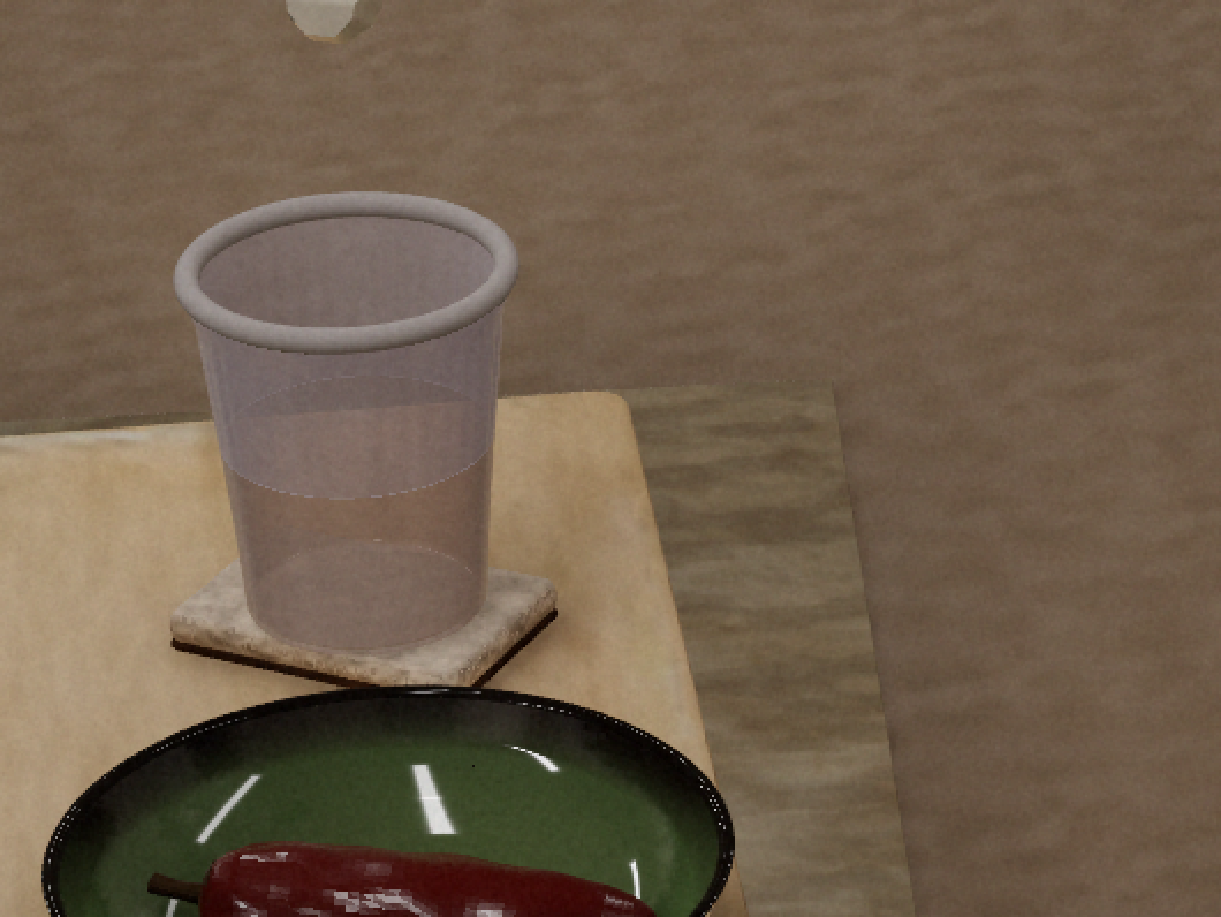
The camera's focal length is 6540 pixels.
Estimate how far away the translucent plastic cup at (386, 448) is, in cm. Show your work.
True size ≈ 14.6 cm
Edges: (328, 193), (431, 642)
Size in the image = sqrt((431 - 328)^2 + (642 - 193)^2) = 461 px
Depth = focal length * true size / size in the image = 6540 * 14.6 / 461 = 207.1 cm
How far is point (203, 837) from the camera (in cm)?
193.6
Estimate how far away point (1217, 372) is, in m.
3.22
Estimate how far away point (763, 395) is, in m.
3.21
